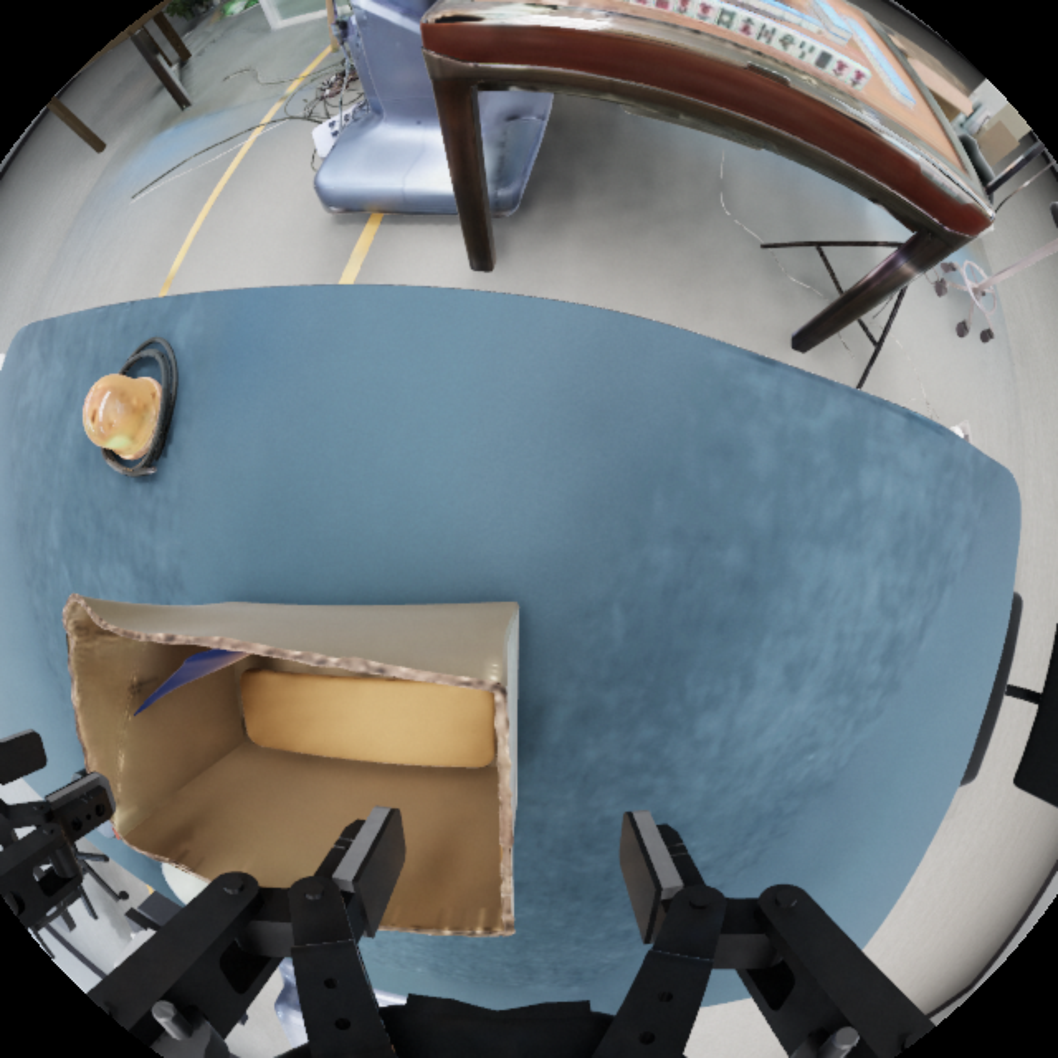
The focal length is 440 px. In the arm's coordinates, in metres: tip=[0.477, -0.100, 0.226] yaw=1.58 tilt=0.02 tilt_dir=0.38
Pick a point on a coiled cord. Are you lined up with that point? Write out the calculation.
Coiled cord: pixel (159, 435)
Where the gripper would land: (519, 667)
Gap right in the picture ≈ -0.303 m
Gap up in the picture ≈ 0.171 m
Picture right, in the arm's axes = (cos(yaw), sin(yaw)) = (cos(1.58), sin(1.58)) = (-0.009, 1.000)
Picture up, in the arm's axes = (-sin(yaw), cos(yaw)) = (-1.000, -0.009)
Move = gap right · picture right + gap up · picture up = -0.303 · (-0.009, 1.000) + 0.171 · (-1.000, -0.009) = (-0.168, -0.305) m
New position = tip + move = (0.477, -0.100) + (-0.168, -0.305) = (0.309, -0.405) m
Distance to move = √((-0.168)² + (-0.305)²) = 0.348 m
Lined up (within 0.02 m)? 0.348 ≥ 0.02, so no
